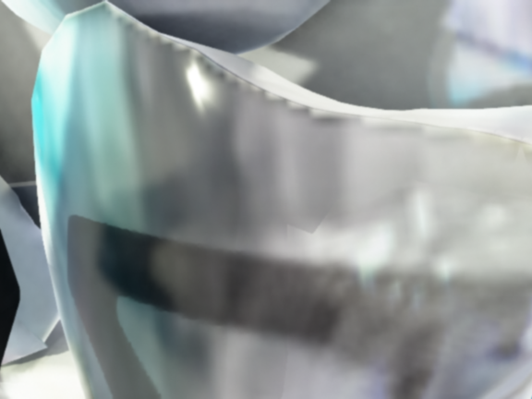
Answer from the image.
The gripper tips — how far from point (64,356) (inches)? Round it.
4in
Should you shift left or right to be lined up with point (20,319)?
Left
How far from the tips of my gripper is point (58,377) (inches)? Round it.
4in
